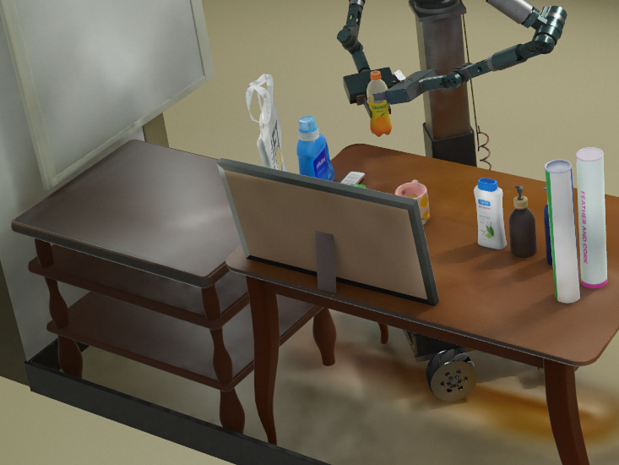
| the dark brown pump bottle at 524,231 to the white gift bag at 270,118 straight line | 0.82 metres |
| the dark brown pump bottle at 524,231 camera depth | 4.45 metres |
| the white bottle at 490,192 range from camera | 4.48 metres |
| the spot at 500,237 camera depth | 4.54 metres |
| camera-to-white gift bag at 270,118 distance | 4.71 metres |
| farther of the spot at 417,267 and the spot at 442,68 | the spot at 442,68 |
